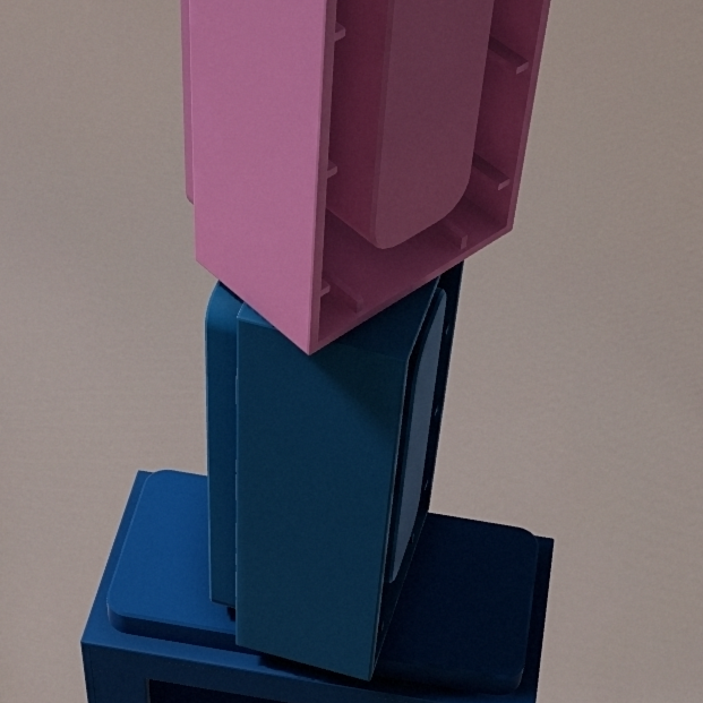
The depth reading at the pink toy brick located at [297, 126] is 159 mm.
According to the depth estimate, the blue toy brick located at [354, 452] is 192 mm from the camera.
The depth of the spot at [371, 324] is 183 mm.
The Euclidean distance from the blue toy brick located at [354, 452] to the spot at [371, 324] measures 18 mm.
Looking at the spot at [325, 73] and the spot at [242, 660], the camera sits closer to the spot at [325, 73].
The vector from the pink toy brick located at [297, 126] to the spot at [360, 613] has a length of 78 mm.
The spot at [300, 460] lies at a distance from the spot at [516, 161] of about 43 mm.
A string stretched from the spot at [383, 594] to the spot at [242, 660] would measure 21 mm.
